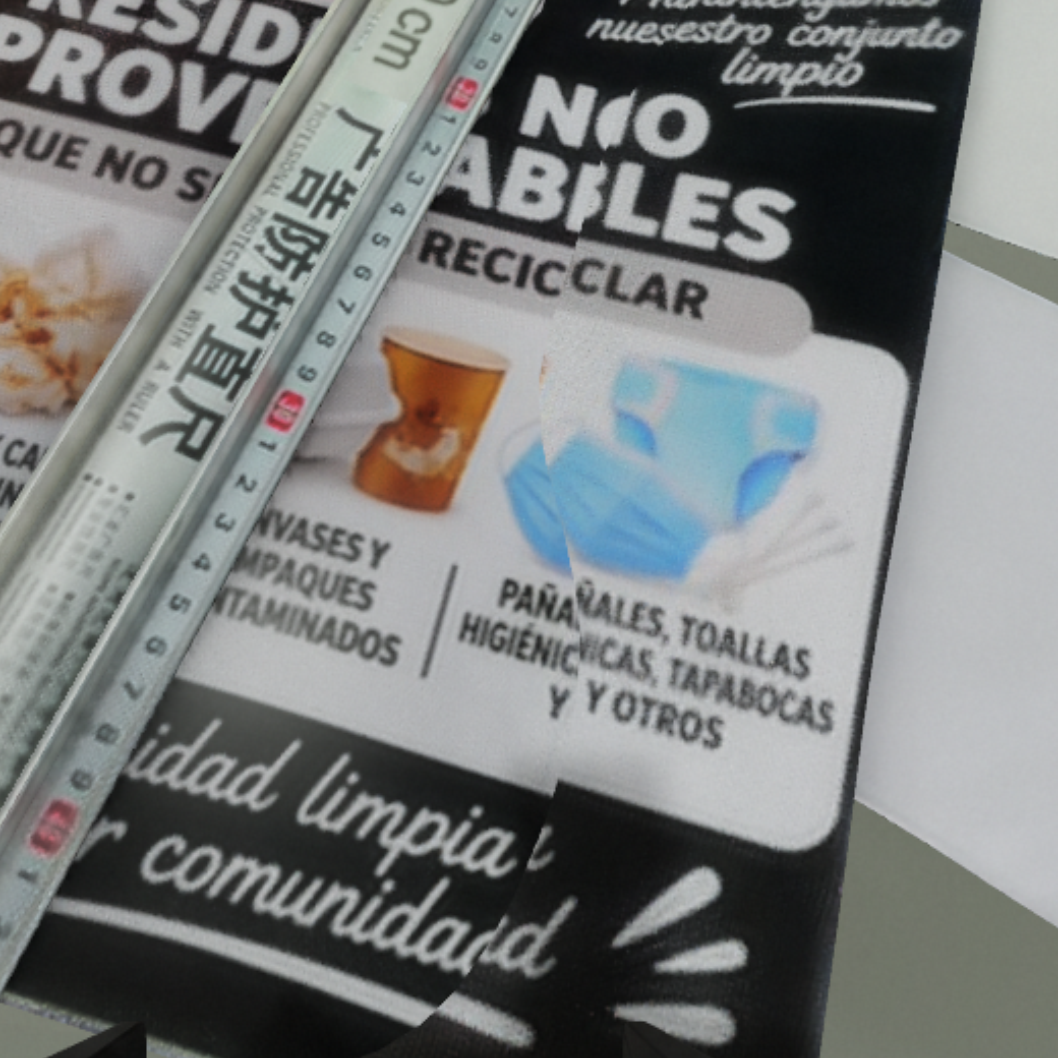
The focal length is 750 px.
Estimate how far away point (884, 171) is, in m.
0.192
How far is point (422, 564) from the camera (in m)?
0.169
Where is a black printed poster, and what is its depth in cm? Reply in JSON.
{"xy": [751, 418], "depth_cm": 17.7}
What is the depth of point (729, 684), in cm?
16.1
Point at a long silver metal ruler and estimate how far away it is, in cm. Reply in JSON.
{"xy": [37, 633], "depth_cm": 16.0}
